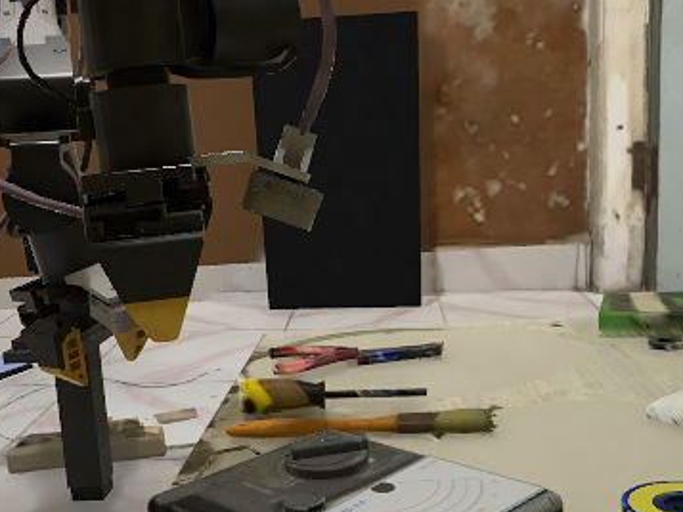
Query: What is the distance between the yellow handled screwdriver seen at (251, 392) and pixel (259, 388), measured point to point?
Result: 6 mm.
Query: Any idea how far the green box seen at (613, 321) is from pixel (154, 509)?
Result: 548 mm.
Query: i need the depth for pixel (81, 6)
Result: 482 mm.
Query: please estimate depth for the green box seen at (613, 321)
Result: 843 mm.
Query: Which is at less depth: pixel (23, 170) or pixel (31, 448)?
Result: Pixel (23, 170).
